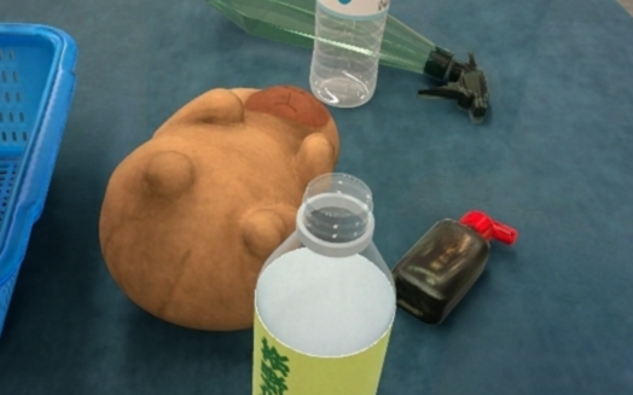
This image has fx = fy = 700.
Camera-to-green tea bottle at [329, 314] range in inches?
The camera is 10.7 inches from the green tea bottle at [329, 314].
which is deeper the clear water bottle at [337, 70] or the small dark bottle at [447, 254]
The clear water bottle.
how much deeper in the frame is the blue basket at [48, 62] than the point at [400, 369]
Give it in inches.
2.7 inches farther.
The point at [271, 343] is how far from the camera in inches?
Roughly 11.4 inches.
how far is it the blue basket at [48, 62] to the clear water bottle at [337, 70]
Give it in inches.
About 9.7 inches.
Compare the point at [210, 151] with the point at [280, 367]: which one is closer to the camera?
The point at [280, 367].
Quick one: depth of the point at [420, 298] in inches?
18.7 inches, roughly.
